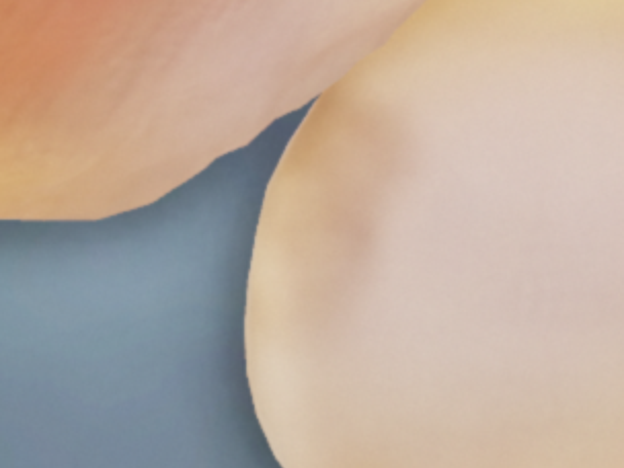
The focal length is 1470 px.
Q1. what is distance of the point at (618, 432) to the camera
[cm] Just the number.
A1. 18.1

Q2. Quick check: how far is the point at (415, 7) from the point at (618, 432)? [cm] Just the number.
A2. 5.7

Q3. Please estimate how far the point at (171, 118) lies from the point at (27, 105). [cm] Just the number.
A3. 1.6

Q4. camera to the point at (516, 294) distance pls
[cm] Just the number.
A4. 18.0

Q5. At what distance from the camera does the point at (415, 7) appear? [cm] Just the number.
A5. 18.1

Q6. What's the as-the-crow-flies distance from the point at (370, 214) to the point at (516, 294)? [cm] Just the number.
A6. 2.0

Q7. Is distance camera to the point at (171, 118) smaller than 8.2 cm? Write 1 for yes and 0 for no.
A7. 0

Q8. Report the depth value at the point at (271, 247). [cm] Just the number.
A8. 17.9

